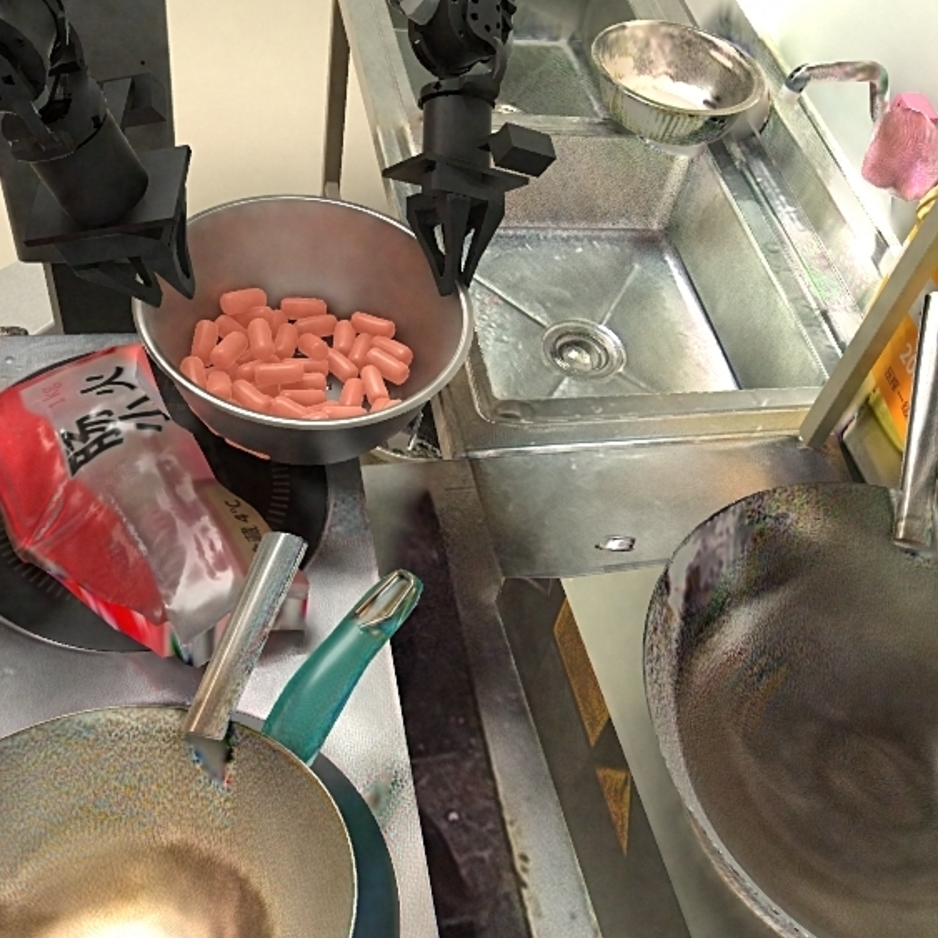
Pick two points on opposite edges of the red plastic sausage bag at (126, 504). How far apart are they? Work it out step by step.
True size ≈ 13.9 cm
Edges: (38, 566), (203, 452)
Apparent size = √((203 - 38)² + (566 - 452)²) = 201 px
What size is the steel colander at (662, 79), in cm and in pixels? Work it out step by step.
True size ≈ 22.9 cm
Edges: (591, 56), (747, 108)
Apparent size = √((747 - 591)² + (108 - 56)²) = 164 px
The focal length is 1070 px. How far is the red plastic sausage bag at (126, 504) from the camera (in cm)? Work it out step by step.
Distance = focal length × true size / apparent size = 1070 × 13.9 / 201 = 74.0 cm
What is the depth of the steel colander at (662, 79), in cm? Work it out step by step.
Distance = focal length × true size / apparent size = 1070 × 22.9 / 164 = 149.4 cm
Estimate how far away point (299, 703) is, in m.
0.63
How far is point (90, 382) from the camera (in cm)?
82.1
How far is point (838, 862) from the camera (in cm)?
74.1
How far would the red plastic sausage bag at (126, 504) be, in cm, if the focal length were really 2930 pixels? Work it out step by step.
Distance = focal length × true size / apparent size = 2930 × 13.9 / 201 = 202.6 cm
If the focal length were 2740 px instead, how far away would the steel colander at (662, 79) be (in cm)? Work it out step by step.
Distance = focal length × true size / apparent size = 2740 × 22.9 / 164 = 382.6 cm
